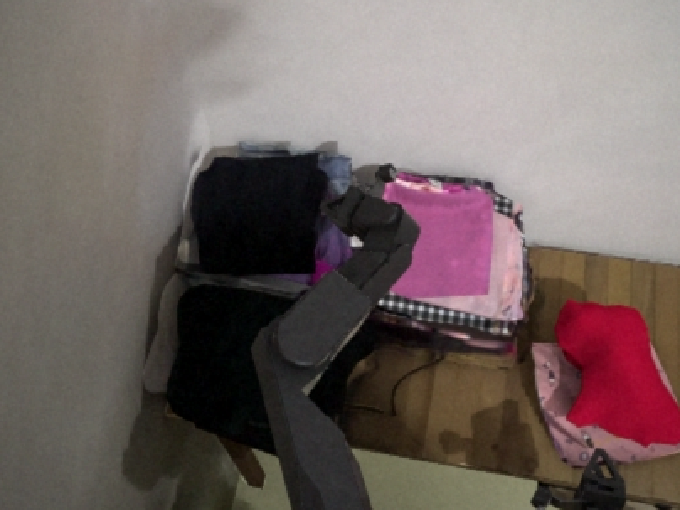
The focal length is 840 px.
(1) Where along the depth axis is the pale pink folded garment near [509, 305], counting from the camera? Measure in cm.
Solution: 156cm.
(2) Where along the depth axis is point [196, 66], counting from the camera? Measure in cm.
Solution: 152cm.
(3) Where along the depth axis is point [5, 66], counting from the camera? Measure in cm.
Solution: 96cm.
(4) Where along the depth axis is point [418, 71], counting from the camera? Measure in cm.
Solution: 142cm.
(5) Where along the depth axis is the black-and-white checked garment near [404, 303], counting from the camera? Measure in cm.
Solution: 159cm.
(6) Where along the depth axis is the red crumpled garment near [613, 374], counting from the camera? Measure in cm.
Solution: 153cm.
